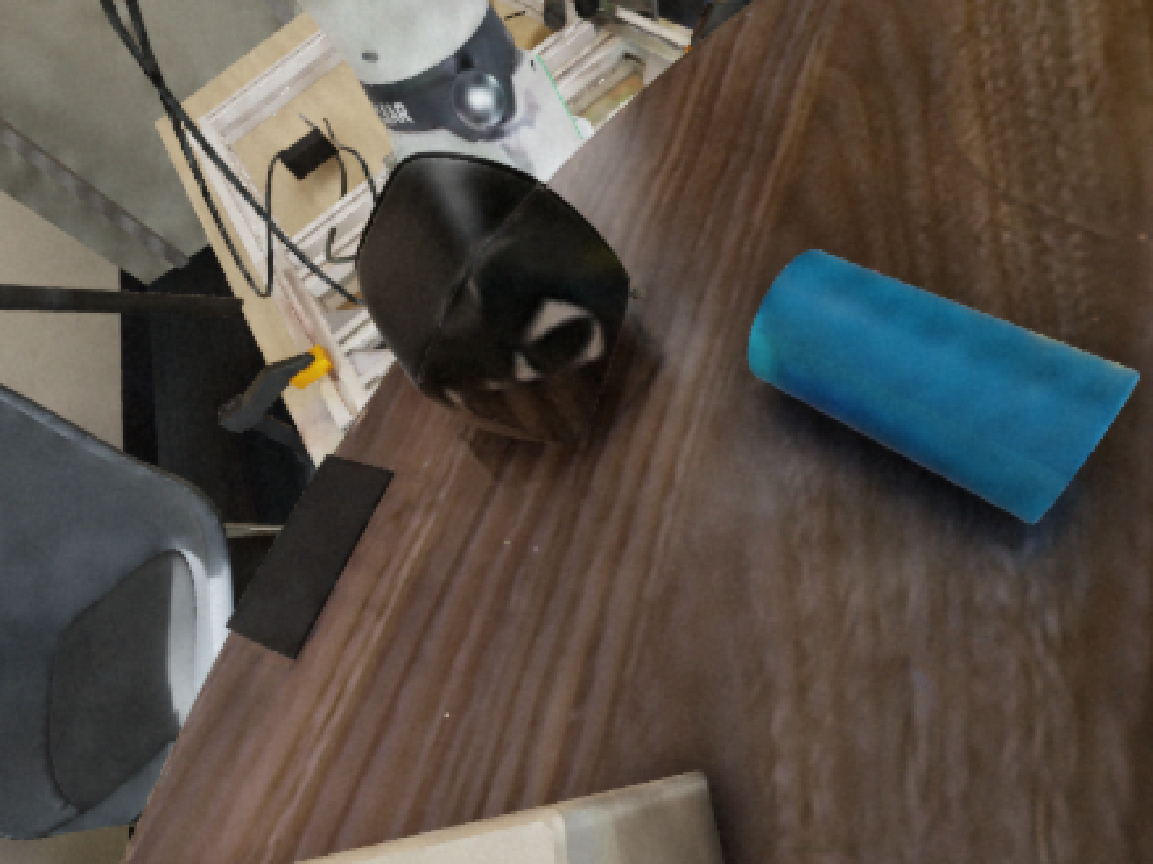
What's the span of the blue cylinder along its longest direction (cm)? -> 5.9 cm, roughly.
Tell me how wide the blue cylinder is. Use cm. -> I'd say 2.8 cm.
